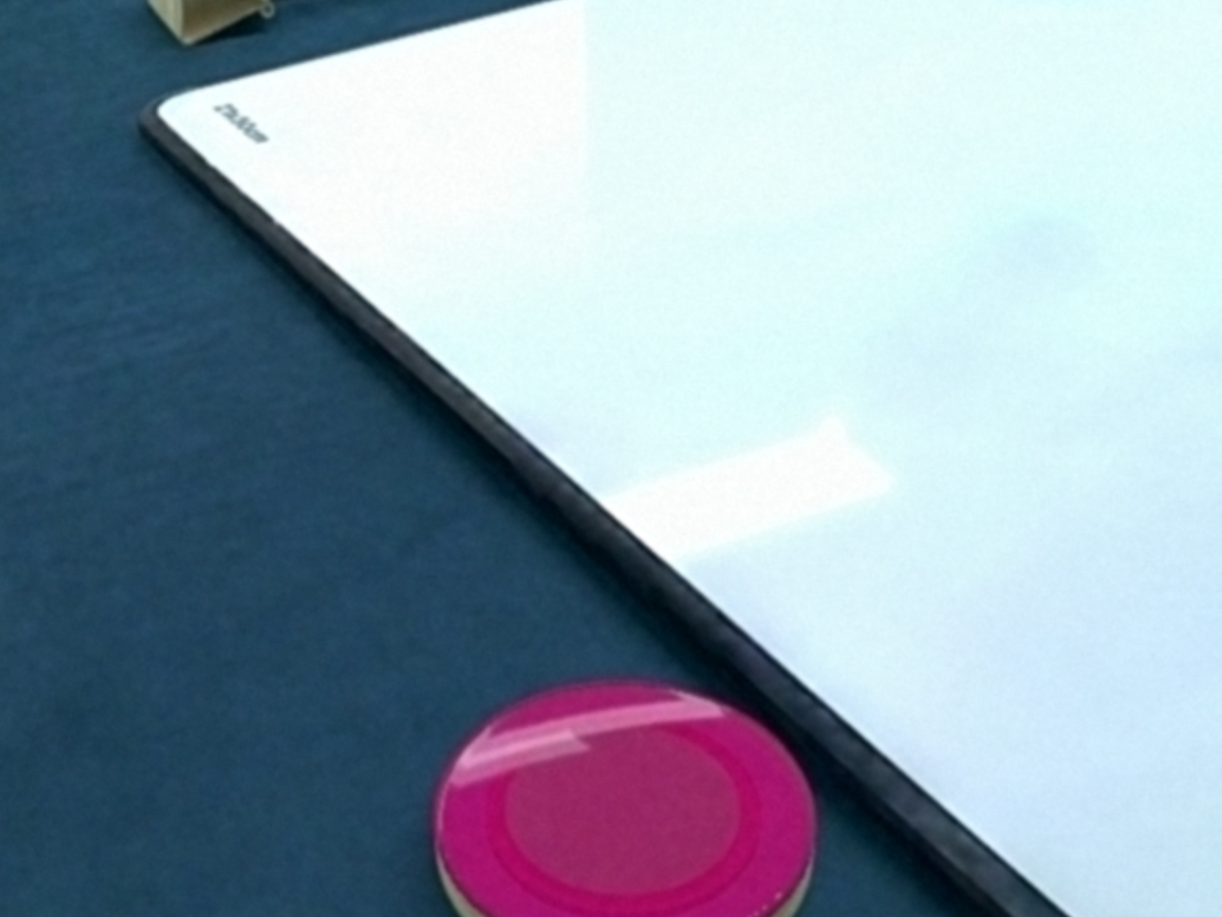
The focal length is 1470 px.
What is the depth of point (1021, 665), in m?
0.130
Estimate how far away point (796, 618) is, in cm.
13.8
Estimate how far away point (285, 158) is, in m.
0.238
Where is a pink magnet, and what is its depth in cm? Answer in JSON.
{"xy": [633, 864], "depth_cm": 11.2}
